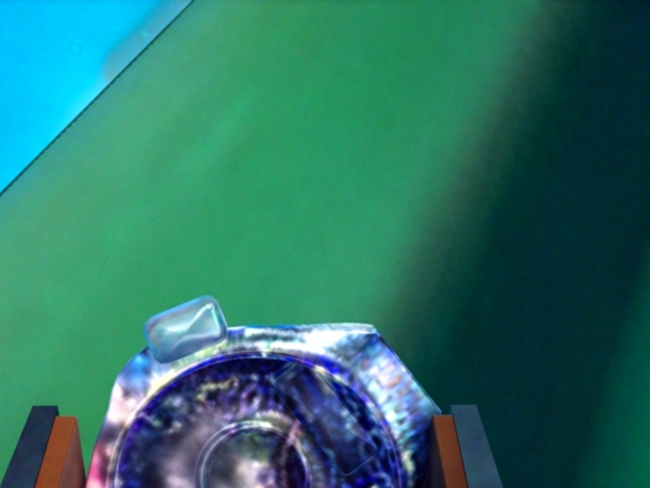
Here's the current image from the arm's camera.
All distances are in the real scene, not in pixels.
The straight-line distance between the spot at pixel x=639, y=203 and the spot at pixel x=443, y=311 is 15.2 centimeters.
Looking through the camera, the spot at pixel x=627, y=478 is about 39.6 centimeters away.
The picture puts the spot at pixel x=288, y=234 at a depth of 36.4 centimeters.
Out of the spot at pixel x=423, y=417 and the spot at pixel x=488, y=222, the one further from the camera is the spot at pixel x=488, y=222.
